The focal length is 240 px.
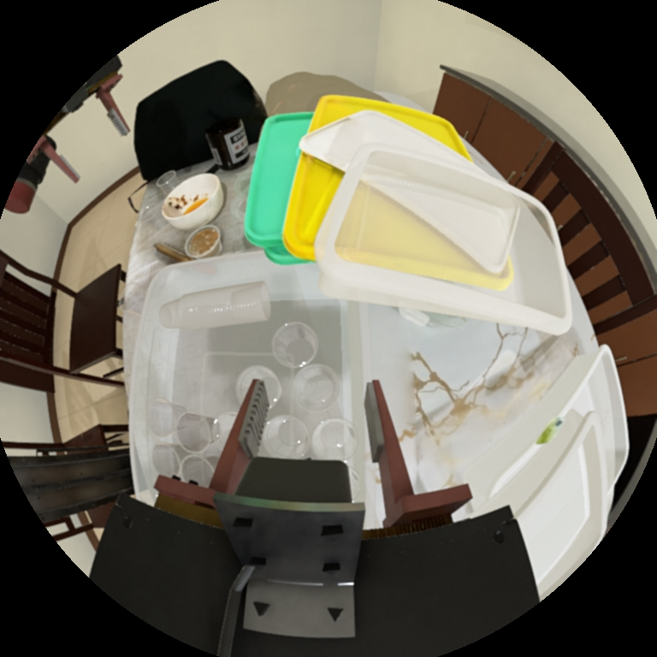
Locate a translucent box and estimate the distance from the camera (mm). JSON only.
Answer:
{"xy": [509, 247], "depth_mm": 177}

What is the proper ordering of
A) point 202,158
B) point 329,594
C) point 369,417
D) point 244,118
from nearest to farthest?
point 329,594
point 369,417
point 244,118
point 202,158

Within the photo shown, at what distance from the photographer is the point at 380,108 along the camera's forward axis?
0.278 m

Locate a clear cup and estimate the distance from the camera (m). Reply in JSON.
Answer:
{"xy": [161, 418], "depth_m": 0.220}

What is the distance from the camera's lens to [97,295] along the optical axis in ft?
2.306

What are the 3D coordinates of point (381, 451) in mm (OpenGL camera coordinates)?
(24, -54, -94)

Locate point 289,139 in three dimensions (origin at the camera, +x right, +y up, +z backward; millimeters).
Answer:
(-53, 257, -251)

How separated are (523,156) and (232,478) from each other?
1.608 m

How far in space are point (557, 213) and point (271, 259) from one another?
146.0 cm

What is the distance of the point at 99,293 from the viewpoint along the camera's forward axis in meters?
0.705

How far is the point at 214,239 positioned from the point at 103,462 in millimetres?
676

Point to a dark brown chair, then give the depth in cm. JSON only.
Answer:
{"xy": [87, 318], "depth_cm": 67.2}

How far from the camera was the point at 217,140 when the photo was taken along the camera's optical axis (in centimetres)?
29.2

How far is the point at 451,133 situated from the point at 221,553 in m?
0.515

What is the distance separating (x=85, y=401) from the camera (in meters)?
0.971

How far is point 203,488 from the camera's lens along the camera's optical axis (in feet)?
0.201

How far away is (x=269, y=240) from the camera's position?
19.7cm

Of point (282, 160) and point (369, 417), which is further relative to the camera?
point (282, 160)

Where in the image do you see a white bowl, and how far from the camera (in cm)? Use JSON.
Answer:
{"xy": [191, 199], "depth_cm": 32.7}

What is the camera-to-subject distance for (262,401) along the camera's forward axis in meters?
0.120

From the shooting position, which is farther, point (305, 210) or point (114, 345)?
point (114, 345)
